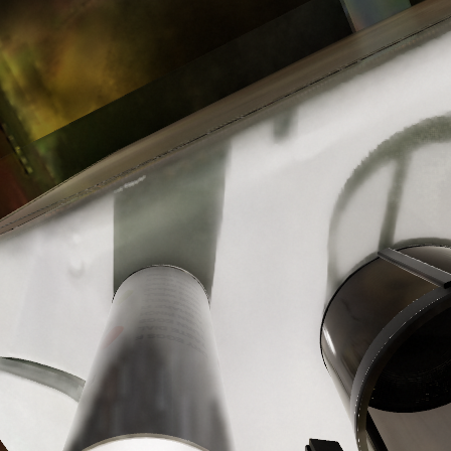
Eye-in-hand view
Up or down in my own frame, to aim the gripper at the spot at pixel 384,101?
Shift up.
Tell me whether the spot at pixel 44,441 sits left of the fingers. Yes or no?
yes
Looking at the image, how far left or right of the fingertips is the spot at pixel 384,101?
Looks like 3.3 inches to the right.
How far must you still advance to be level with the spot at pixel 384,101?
2.8 inches along the approach axis.
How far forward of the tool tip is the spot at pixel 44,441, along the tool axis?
Something like 4.4 inches.
